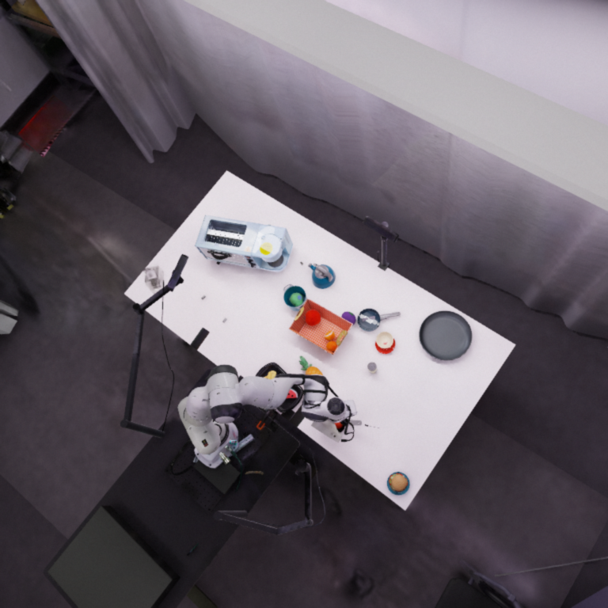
Relative to the camera, the large dark grey pan at <443, 337> sits at a depth of 266 cm.
The blue kettle at <324, 284> lies at a distance from the red checkered basket at <342, 325> of about 24 cm.
The vector from the large dark grey pan at <443, 337> to the light blue boxy toy at <275, 241> has a length of 94 cm.
The spot at pixel <372, 226> is at a depth of 248 cm.
Measured from the camera, the spot at pixel <203, 581> is 321 cm away.
From where the picture was taken, the red checkered basket at <342, 325> is about 273 cm away.
